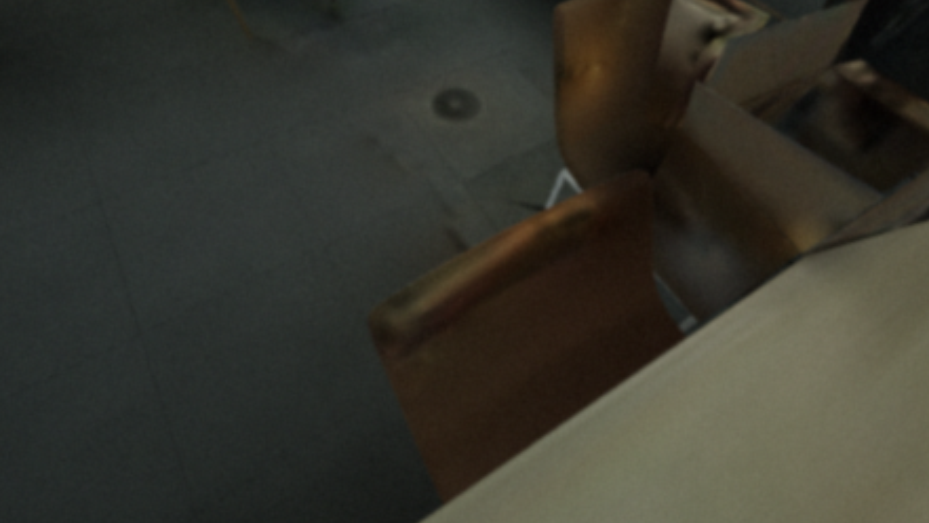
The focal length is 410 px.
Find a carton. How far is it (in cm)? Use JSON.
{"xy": [856, 148], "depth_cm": 67.2}
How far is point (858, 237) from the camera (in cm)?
42.0
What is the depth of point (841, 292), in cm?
44.6
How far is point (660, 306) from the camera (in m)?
0.671
